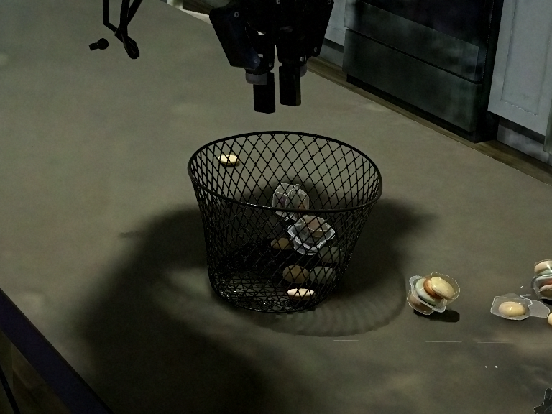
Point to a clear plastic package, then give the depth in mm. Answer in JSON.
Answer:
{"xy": [550, 284], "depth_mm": 989}

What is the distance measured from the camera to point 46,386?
95.87 inches

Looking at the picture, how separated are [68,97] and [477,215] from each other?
0.574m

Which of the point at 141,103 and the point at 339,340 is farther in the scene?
the point at 141,103

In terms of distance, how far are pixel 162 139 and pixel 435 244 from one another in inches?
15.30

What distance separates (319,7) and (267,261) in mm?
243

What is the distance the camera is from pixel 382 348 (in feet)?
2.986

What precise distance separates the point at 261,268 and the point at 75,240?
7.21 inches

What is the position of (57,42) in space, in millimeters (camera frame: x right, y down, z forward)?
(-331, -249, 1663)

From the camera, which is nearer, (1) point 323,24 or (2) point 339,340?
(2) point 339,340

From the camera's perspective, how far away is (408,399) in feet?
2.764

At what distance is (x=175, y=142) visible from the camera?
1.311 m

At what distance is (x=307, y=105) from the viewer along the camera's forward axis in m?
1.470

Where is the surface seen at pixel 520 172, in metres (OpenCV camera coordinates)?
(0.289, -0.040, 1.294)

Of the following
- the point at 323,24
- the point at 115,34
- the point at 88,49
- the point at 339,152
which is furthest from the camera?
the point at 88,49

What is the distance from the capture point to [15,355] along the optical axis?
254.2cm

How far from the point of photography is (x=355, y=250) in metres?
1.075

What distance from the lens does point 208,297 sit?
3.186 feet
